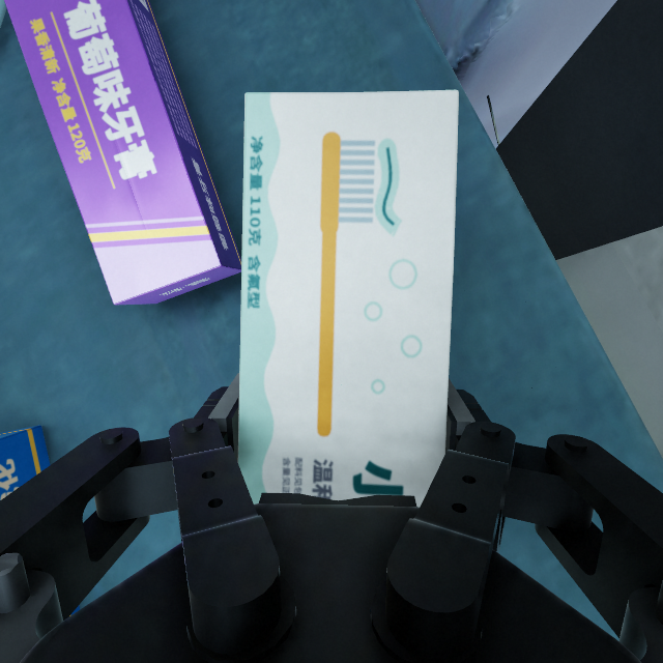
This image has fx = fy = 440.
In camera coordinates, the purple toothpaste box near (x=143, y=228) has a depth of 0.20m.
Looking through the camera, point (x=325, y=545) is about 0.07m away.
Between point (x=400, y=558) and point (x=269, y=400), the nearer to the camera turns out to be point (x=400, y=558).
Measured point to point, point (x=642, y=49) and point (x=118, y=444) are 0.35m apart.
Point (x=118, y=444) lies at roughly 0.10m from the camera.
